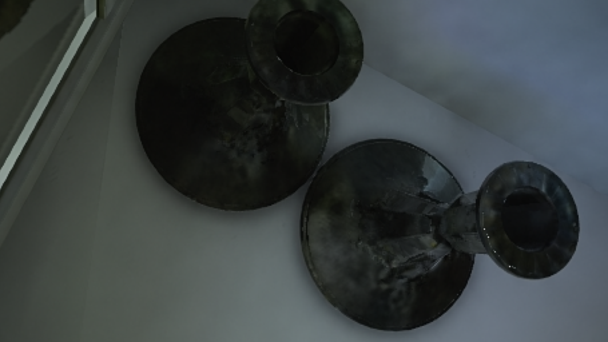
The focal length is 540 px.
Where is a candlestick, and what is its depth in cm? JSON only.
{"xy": [402, 245], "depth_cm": 22.9}
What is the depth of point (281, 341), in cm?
24.1
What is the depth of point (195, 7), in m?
0.257
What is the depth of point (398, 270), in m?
0.240
